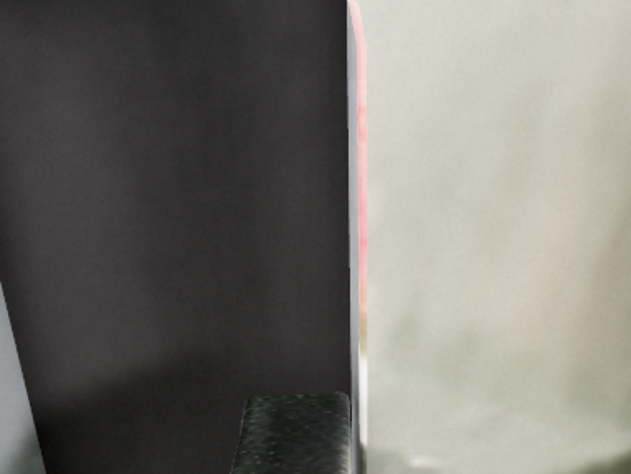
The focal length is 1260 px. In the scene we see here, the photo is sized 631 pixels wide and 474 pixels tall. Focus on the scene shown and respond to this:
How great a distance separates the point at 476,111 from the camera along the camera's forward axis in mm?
69

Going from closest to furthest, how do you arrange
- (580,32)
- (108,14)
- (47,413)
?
(580,32), (108,14), (47,413)

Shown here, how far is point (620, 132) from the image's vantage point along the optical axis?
7.0cm

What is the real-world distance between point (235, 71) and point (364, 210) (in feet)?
0.079

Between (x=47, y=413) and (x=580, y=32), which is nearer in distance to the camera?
(x=580, y=32)

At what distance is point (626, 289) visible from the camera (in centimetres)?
7.7

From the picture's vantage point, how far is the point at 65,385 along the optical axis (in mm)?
111

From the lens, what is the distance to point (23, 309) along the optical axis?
0.348 feet

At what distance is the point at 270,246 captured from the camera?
10.2 cm

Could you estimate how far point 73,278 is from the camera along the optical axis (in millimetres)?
104

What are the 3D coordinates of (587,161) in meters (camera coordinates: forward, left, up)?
(0.071, -0.015, 0.004)

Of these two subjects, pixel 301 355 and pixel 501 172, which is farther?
pixel 301 355

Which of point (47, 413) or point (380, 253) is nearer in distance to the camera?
point (380, 253)

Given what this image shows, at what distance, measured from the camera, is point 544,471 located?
87 mm

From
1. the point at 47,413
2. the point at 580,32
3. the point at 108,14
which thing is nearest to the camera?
the point at 580,32

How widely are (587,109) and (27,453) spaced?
2.43 inches

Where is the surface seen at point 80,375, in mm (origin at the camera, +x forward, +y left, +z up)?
(111, 21, -12)

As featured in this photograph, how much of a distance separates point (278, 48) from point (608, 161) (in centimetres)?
3.0

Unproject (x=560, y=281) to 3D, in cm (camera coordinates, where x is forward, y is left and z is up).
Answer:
(7.6, -1.5, -0.3)

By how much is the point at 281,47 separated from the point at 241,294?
2.3cm

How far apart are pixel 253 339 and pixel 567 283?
3.9cm

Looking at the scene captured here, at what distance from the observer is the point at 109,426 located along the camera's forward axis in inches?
4.51

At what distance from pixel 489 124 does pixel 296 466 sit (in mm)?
26
